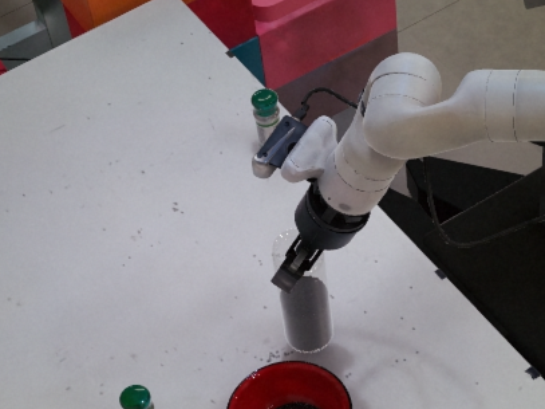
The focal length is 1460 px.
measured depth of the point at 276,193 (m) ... 2.11
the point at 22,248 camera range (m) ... 2.10
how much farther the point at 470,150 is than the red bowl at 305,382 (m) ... 1.01
